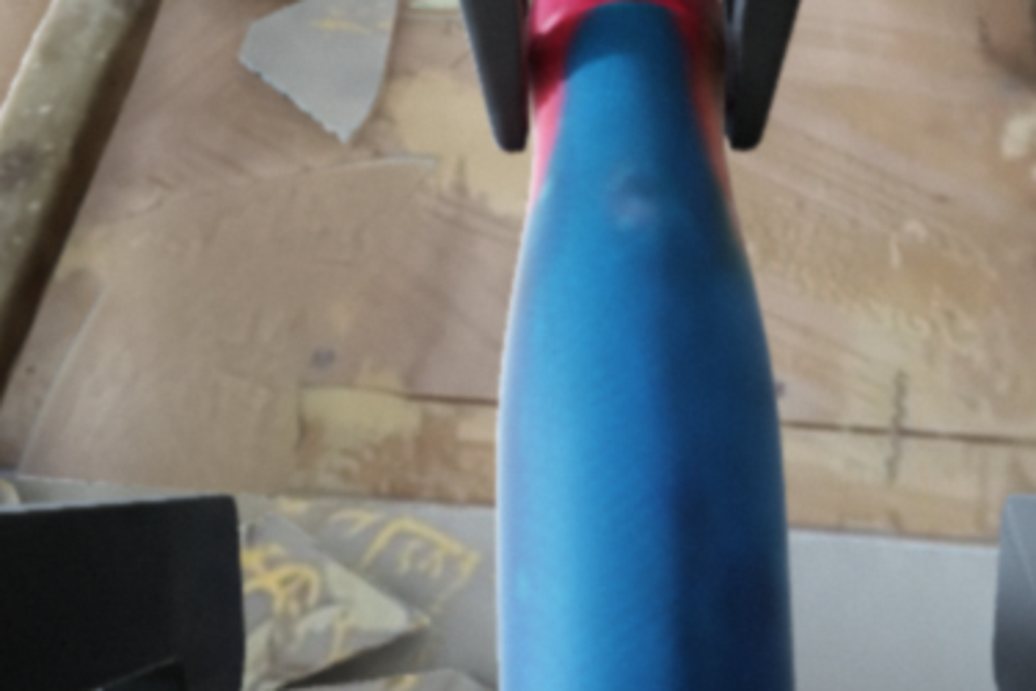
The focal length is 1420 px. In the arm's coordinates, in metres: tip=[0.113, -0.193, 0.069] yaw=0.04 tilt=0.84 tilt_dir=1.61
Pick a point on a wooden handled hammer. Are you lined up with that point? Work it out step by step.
Wooden handled hammer: pixel (78, 81)
Where the gripper would land if lowered vertically: (616, 667)
Offset right in the picture ~ -0.128 m
Offset up in the picture ~ 0.194 m
Picture right, in the arm's axes = (cos(yaw), sin(yaw)) = (cos(0.04), sin(0.04)) = (0.999, 0.040)
Picture up, in the arm's axes = (-sin(yaw), cos(yaw)) = (-0.040, 0.999)
Move = offset right * picture right + offset up * picture up = -0.128 * (0.999, 0.040) + 0.194 * (-0.040, 0.999) = (-0.136, 0.189) m
Target = tip + move = (0.113, -0.193) + (-0.136, 0.189) = (-0.023, -0.004) m
Distance to move = sqrt((-0.136)**2 + 0.189**2) = 0.233 m
Lined up (within 0.02 m)? 0.233 >= 0.02, so no
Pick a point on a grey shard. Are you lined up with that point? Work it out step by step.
Grey shard: pixel (337, 23)
Where the gripper would land if lowered vertically: (616, 667)
Offset right in the picture ~ -0.073 m
Offset up in the picture ~ 0.237 m
Picture right, in the arm's axes = (cos(yaw), sin(yaw)) = (cos(0.04), sin(0.04)) = (0.999, 0.040)
Picture up, in the arm's axes = (-sin(yaw), cos(yaw)) = (-0.040, 0.999)
Move = offset right * picture right + offset up * picture up = -0.073 * (0.999, 0.040) + 0.237 * (-0.040, 0.999) = (-0.082, 0.234) m
Target = tip + move = (0.113, -0.193) + (-0.082, 0.234) = (0.031, 0.041) m
Distance to move = sqrt((-0.082)**2 + 0.234**2) = 0.248 m
Lined up (within 0.02 m)? 0.248 >= 0.02, so no
